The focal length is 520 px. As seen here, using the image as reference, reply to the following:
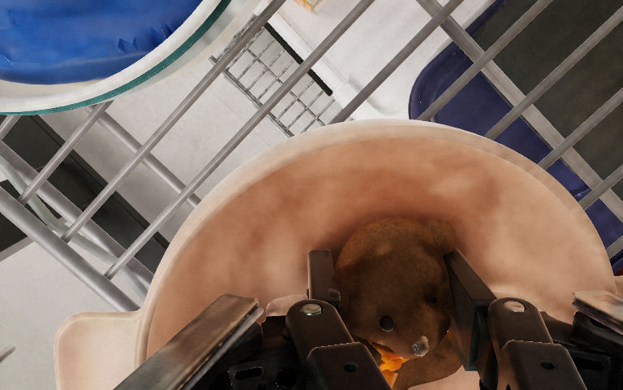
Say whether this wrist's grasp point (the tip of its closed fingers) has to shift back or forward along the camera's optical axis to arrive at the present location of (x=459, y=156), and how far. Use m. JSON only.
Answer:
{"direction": "back", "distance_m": 0.029}

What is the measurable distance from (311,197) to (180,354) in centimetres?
7.5

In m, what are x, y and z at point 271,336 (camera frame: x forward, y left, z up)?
(0.124, 0.010, -0.034)

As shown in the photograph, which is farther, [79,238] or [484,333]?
[79,238]

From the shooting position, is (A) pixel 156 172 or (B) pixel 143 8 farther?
(A) pixel 156 172

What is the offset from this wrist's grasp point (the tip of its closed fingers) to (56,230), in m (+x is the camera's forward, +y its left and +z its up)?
(0.017, 0.117, 0.014)

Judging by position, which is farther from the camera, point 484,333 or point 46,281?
point 46,281

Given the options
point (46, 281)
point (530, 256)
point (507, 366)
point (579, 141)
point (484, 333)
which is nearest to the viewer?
point (507, 366)

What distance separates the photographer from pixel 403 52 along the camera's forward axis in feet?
0.54

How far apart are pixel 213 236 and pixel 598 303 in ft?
0.33

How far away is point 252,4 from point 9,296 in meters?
1.07

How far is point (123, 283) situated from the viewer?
992 mm

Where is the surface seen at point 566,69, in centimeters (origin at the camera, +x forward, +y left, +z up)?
(16.4, -8.1, 4.0)

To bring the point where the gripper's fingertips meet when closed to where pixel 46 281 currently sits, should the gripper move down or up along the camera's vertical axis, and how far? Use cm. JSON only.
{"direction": "down", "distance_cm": 14.0}

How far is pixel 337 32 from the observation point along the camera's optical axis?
0.16 metres

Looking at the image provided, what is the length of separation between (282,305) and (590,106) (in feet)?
1.62

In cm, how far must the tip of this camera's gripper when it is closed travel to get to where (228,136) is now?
77.4

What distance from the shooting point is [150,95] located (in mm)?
904

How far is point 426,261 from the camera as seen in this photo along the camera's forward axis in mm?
148

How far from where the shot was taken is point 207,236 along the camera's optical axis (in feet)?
0.48

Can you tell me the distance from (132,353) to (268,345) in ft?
0.10

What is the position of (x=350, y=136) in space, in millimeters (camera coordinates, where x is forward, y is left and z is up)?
(108, -8, 12)

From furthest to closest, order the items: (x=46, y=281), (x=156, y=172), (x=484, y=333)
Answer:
(x=46, y=281)
(x=156, y=172)
(x=484, y=333)

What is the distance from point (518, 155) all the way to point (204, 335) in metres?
0.08

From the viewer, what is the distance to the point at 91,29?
11.5 cm

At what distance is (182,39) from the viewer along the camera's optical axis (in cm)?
10.7

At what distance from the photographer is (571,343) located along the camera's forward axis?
122 millimetres
